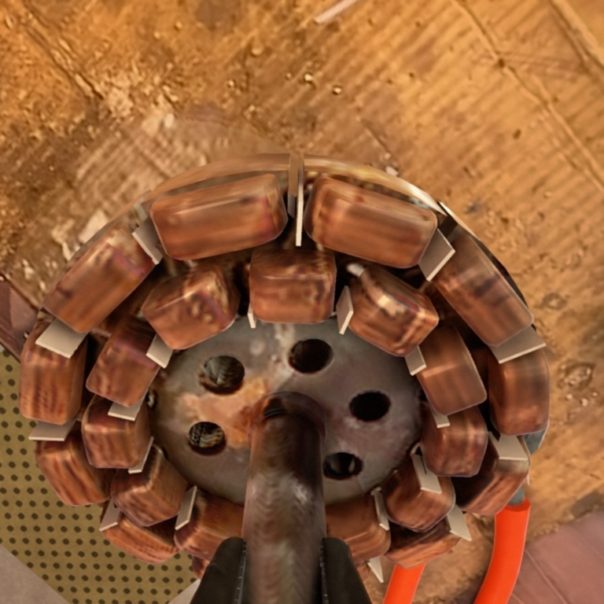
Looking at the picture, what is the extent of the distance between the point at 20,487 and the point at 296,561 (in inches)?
33.83

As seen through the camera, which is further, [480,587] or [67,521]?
[67,521]

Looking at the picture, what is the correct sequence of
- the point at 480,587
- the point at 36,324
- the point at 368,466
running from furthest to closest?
the point at 480,587 > the point at 368,466 > the point at 36,324

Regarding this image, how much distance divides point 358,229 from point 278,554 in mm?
59

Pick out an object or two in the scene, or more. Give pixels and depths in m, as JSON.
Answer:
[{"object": "copper wound motor stator", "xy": [200, 434], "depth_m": 0.129}]

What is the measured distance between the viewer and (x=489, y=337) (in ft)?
0.323

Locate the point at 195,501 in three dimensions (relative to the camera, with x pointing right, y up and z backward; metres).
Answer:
(-0.030, -0.056, -0.131)

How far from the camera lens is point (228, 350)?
0.110 metres

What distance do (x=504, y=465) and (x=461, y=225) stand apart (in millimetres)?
64

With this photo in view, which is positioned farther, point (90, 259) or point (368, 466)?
point (368, 466)

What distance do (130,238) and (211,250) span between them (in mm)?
18

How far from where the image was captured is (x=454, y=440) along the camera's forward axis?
11.0 cm

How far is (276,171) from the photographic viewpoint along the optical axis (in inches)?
3.55

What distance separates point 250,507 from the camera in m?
0.093

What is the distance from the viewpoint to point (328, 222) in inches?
3.41

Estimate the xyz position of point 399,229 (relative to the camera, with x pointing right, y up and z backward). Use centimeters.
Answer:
(1.8, 1.3, -8.7)

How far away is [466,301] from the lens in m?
0.094

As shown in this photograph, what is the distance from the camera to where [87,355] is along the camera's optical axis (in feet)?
0.364
